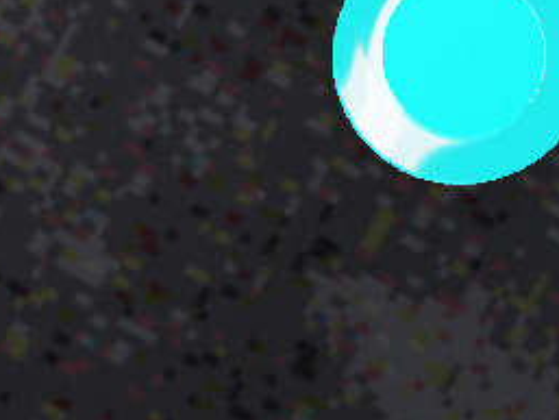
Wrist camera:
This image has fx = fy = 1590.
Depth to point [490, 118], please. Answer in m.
Around 0.174 metres.
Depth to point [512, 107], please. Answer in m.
Around 0.174 metres.
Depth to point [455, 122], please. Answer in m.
Around 0.174 metres.
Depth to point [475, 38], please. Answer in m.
Around 0.174 metres.
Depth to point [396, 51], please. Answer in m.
Around 0.174 metres.
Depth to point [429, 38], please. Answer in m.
Around 0.174 metres.
